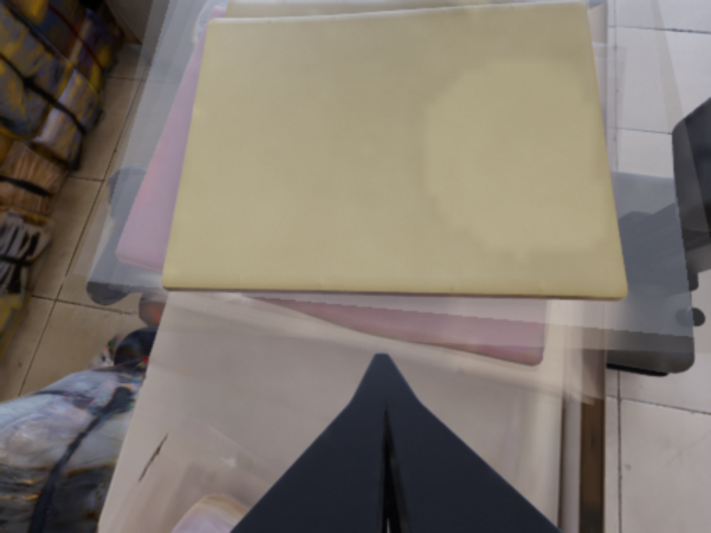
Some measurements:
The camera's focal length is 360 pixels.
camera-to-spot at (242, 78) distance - 261 millimeters
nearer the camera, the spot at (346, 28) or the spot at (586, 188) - the spot at (586, 188)
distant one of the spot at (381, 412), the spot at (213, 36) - the spot at (213, 36)
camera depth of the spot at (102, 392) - 449 millimeters
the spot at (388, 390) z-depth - 82 millimeters
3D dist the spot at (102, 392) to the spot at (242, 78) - 421 millimeters
